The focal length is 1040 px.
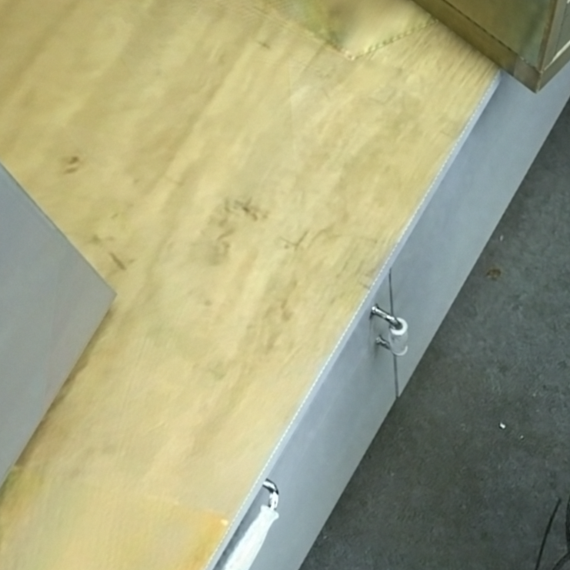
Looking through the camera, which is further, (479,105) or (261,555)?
(261,555)

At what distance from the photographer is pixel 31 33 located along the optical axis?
96.9cm

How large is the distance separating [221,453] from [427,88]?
14.23 inches

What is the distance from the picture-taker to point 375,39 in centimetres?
92.4

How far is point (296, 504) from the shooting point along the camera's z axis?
122.4 centimetres

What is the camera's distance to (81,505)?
2.718ft

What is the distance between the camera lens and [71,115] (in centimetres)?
93.7

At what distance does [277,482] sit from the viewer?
1.037 meters

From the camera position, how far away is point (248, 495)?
32.12 inches

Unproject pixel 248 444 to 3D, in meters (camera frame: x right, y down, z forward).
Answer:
(-0.029, 0.126, 0.827)

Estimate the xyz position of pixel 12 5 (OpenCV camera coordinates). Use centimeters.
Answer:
(-26.0, -26.8, 98.1)

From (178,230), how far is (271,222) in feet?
0.265

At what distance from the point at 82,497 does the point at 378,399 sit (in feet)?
2.208

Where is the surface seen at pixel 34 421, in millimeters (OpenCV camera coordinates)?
(-191, 104, 794)

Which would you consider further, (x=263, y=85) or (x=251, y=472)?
(x=263, y=85)

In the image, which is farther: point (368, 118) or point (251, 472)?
point (368, 118)

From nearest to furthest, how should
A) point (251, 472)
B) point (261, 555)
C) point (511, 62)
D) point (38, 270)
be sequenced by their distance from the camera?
point (38, 270)
point (251, 472)
point (511, 62)
point (261, 555)

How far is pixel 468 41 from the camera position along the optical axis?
0.907 metres

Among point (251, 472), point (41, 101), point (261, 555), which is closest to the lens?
point (251, 472)

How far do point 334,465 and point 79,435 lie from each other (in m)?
0.572

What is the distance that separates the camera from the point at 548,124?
165.6 cm

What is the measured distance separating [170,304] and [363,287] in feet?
0.533

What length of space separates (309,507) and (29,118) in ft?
2.123
